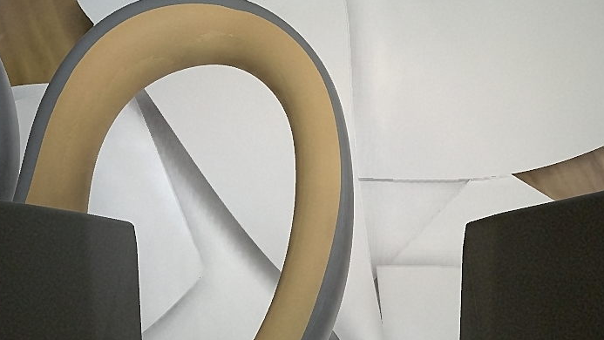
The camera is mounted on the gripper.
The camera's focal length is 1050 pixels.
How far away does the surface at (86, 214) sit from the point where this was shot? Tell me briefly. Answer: It's 7.0 cm away.
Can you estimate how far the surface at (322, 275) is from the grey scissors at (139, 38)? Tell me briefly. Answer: That's roughly 3.7 cm.
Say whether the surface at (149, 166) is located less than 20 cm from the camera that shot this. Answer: No.
